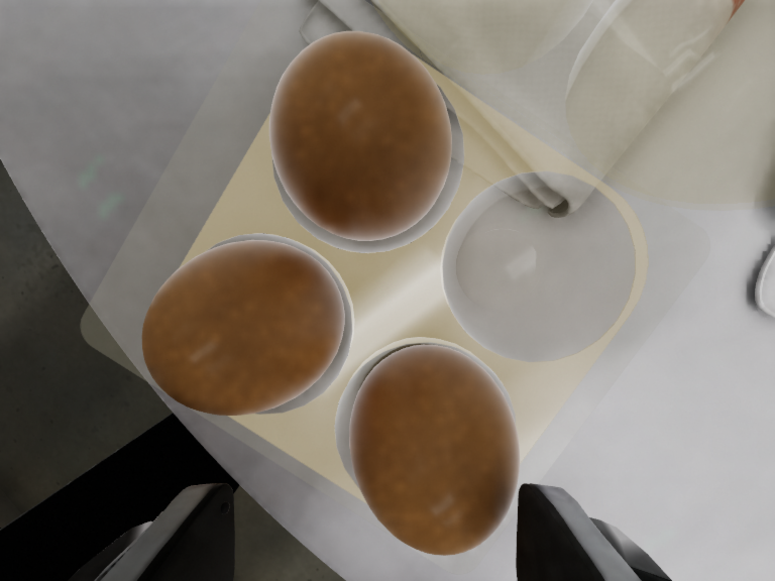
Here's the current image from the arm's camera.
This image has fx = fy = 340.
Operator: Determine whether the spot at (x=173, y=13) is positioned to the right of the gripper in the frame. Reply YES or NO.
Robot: NO
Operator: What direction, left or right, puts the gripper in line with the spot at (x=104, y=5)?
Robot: left
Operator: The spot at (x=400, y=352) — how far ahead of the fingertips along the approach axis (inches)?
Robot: 1.1
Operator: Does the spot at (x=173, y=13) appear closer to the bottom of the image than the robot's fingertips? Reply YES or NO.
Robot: NO
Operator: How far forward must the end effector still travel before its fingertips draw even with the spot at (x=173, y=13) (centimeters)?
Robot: 5.8
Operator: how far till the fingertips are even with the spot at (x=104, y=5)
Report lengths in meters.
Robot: 0.059
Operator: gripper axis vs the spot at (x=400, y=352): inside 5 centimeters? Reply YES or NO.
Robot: YES
